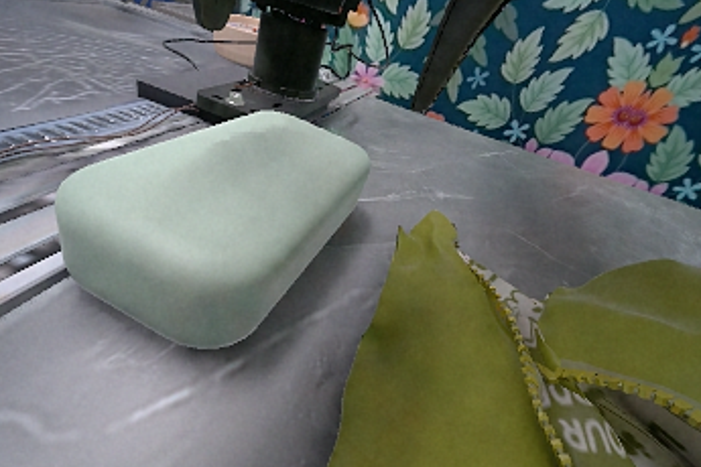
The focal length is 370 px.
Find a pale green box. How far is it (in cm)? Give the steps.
Location: (269, 183)
Opposite edges: (139, 150), (296, 278)
Apparent span = √((296 - 139)² + (278 - 150)²) = 203 px
Physical span ≈ 8.2 cm
Depth = focal length · physical span / apparent span = 370 · 8.2 / 203 = 14.9 cm
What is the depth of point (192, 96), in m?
0.314
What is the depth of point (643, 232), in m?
0.355
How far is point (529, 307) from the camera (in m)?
0.171
